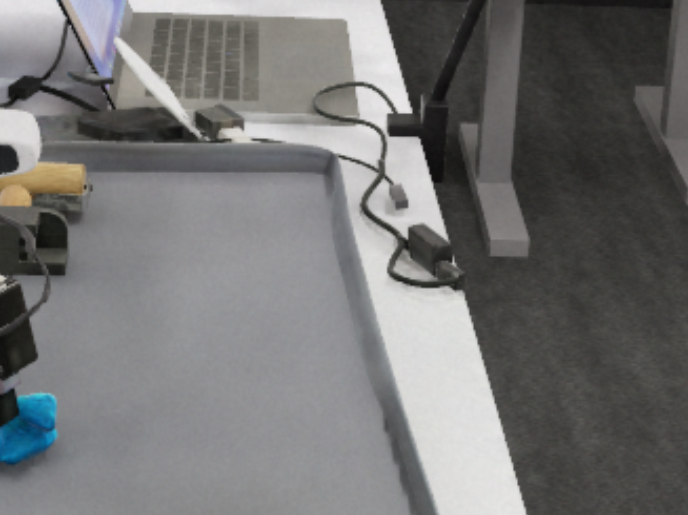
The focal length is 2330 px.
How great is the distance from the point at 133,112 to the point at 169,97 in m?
0.04

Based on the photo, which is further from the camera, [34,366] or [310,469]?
[34,366]

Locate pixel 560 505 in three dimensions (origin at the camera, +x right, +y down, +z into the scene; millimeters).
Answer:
(300, 344, 3247)

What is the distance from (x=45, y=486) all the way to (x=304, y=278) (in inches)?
16.55

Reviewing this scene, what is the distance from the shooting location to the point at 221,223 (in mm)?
1996

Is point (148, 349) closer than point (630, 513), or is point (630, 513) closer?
point (148, 349)

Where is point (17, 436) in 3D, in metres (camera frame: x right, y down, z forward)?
(-0.218, 0.119, 1.548)

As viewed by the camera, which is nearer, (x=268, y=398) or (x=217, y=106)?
(x=268, y=398)

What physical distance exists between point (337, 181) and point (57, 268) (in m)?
0.31

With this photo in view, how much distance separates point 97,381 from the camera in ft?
5.52

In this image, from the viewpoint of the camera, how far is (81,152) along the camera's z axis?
2100 mm

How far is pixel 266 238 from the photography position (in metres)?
1.97

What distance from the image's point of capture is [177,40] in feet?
8.11

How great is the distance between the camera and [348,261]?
1.90 m

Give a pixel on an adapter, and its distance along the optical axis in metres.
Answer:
(421, 249), 1.918 metres

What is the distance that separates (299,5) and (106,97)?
48.5 centimetres

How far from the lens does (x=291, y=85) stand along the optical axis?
7.698 feet

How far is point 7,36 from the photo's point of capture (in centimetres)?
250.3
